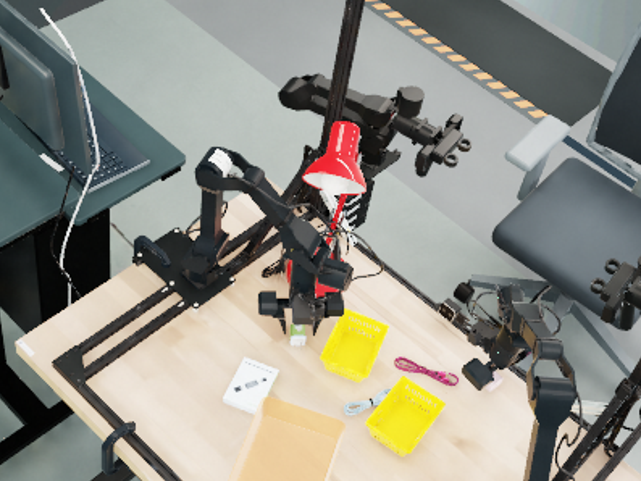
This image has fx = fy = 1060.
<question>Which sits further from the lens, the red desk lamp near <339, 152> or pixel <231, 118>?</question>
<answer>Pixel <231, 118>.</answer>
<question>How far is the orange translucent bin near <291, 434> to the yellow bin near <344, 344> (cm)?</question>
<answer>26cm.</answer>
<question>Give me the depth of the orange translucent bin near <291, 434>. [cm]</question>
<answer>225cm.</answer>
